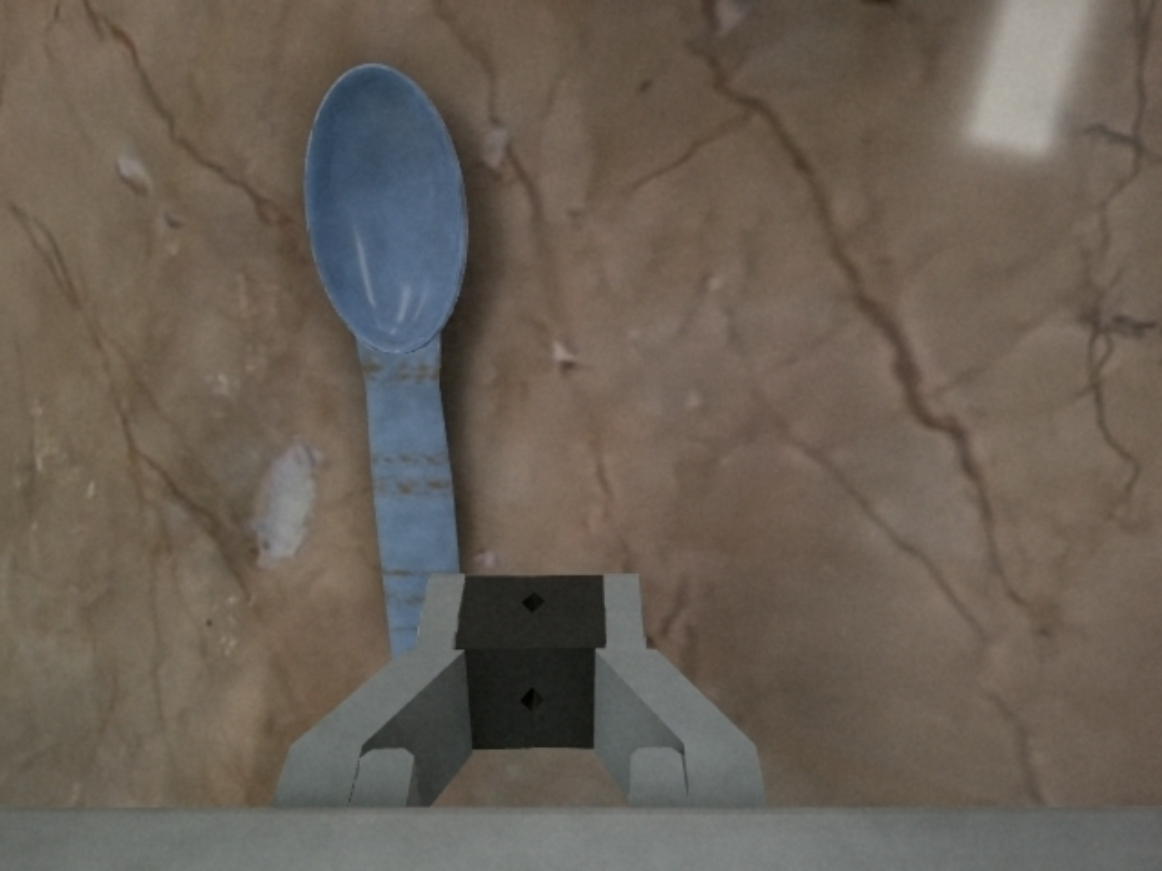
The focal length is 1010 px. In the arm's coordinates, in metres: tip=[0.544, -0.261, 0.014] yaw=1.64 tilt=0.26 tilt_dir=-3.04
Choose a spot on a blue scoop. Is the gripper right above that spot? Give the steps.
Blue scoop: at (371, 175)
Going straight down, the gripper lands at: (558, 431)
Error right in the picture ≈ -0.040 m
Error up in the picture ≈ 0.059 m
Picture right, in the arm's axes = (cos(yaw), sin(yaw)) = (cos(1.64), sin(1.64)) = (-0.069, 0.998)
Picture up, in the arm's axes = (-sin(yaw), cos(yaw)) = (-0.998, -0.069)
Move = error right · picture right + error up · picture up = -0.040 · (-0.069, 0.998) + 0.059 · (-0.998, -0.069) = (-0.056, -0.044) m
New position = tip + move = (0.544, -0.261) + (-0.056, -0.044) = (0.488, -0.305) m
Distance to move = √((-0.056)² + (-0.044)²) = 0.071 m
Lined up (within 0.02 m)? 0.071 ≥ 0.02, so no
